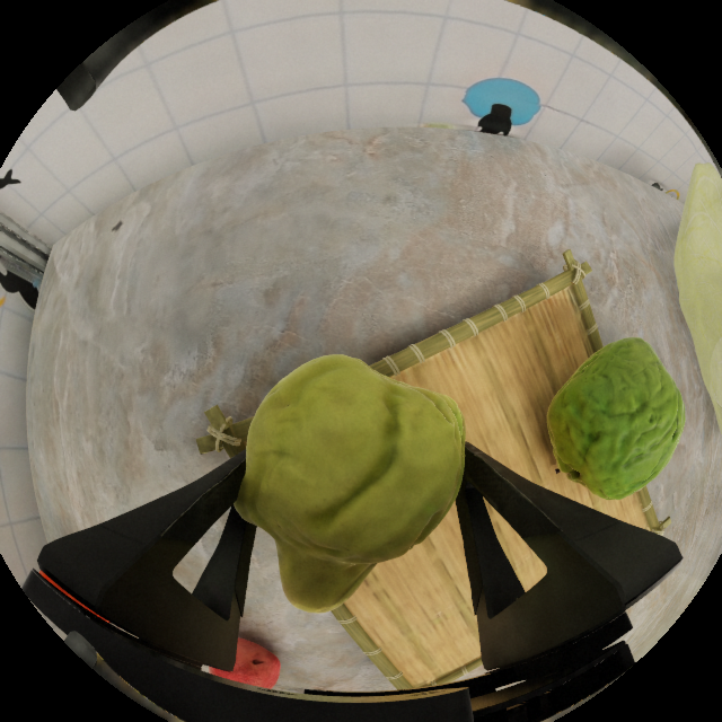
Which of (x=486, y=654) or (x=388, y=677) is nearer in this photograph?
(x=486, y=654)

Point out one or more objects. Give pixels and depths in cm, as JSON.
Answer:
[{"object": "yellow-green pear", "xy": [334, 483], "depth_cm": 5.2}, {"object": "green fruit", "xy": [618, 424], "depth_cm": 7.3}]

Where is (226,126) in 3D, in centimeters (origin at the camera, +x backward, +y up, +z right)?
(-16.7, 20.6, -11.8)

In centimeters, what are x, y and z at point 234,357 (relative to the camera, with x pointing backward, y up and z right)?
(-14.3, 0.2, -6.9)

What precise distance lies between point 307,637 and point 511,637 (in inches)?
5.61

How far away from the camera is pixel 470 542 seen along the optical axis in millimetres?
71

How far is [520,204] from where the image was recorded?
0.546ft

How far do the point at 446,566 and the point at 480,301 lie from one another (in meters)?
0.148

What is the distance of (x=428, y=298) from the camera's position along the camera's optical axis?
150 mm

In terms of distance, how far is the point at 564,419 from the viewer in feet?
0.317

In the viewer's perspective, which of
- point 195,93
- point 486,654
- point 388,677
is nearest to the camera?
point 486,654

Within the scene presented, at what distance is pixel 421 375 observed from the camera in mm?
131

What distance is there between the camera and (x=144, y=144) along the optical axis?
0.480 feet

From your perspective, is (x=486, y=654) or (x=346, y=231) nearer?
(x=486, y=654)

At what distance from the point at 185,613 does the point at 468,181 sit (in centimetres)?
26.0

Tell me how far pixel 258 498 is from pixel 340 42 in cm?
27.5

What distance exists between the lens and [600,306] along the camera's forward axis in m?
0.152

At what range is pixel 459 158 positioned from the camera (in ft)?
0.572
